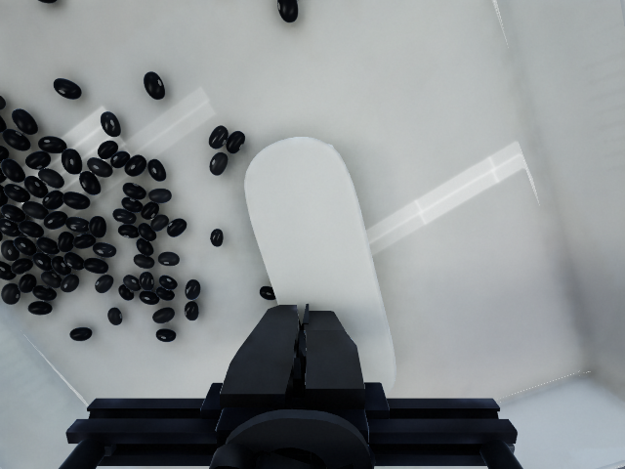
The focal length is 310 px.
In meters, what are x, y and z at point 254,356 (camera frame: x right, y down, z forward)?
(-0.015, 0.031, 0.080)

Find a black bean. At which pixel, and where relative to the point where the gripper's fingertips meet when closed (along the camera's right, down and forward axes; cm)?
(37, 230), offset (-10.6, -3.8, 1.4)

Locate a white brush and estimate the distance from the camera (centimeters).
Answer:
[324, 219], 10.0 centimeters

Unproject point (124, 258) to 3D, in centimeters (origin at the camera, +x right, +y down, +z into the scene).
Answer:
(-8.0, 1.0, 13.3)

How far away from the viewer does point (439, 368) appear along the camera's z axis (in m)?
0.146

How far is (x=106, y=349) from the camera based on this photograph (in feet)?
0.473

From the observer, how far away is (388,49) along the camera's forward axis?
0.111 m

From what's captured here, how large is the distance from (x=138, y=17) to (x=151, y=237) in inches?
3.12

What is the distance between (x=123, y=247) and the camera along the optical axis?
0.131 metres

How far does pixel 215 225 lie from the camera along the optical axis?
0.422ft

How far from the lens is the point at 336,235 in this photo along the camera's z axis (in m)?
0.102

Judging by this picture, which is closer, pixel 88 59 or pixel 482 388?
pixel 88 59

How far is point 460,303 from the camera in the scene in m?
0.137

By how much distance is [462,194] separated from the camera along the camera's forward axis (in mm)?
125

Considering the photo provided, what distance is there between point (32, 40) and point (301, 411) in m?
0.151

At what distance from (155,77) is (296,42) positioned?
0.168 feet

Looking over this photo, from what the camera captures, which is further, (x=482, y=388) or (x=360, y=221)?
(x=482, y=388)
